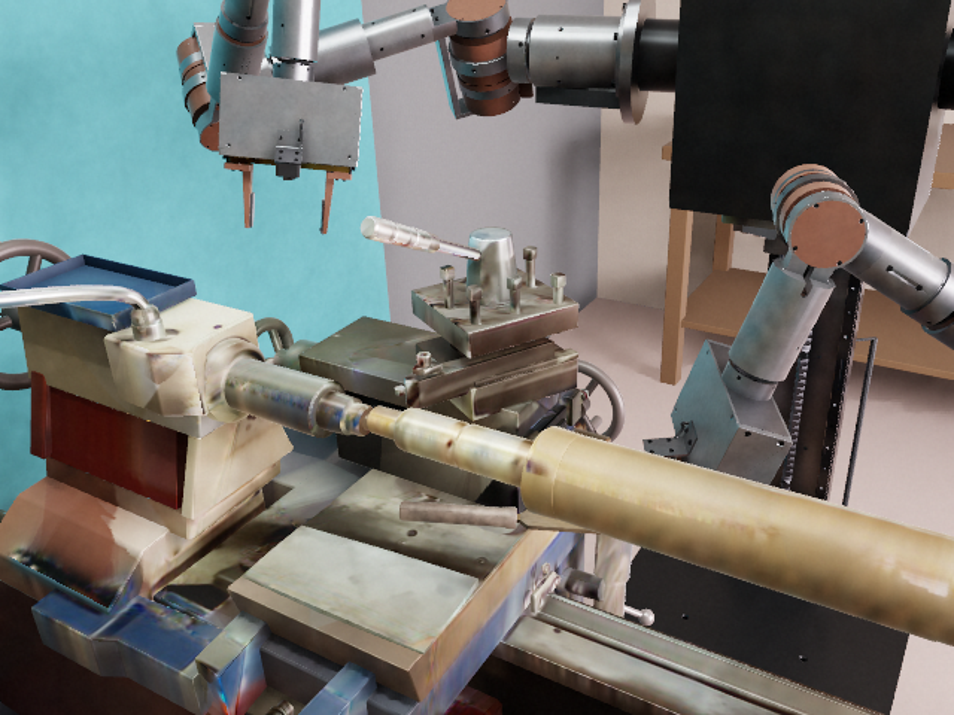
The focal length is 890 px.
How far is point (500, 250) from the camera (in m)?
0.827
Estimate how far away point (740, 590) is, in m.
1.569
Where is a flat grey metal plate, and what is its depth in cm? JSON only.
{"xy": [351, 581], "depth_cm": 79.7}
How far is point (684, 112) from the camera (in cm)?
108.7
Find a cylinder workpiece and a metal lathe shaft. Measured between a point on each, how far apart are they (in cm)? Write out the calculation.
Cylinder workpiece: at (567, 489), depth ≈ 63.0 cm
Metal lathe shaft: at (494, 452), depth ≈ 67.6 cm
Offset in the image plane ≈ 5.5 cm
Depth offset = 67.6 - 63.0 = 4.6 cm
Straight-line distance = √(offset in the image plane² + depth offset²) = √(5.5² + 4.6²) = 7.2 cm
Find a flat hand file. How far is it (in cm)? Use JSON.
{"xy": [449, 516], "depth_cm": 79.5}
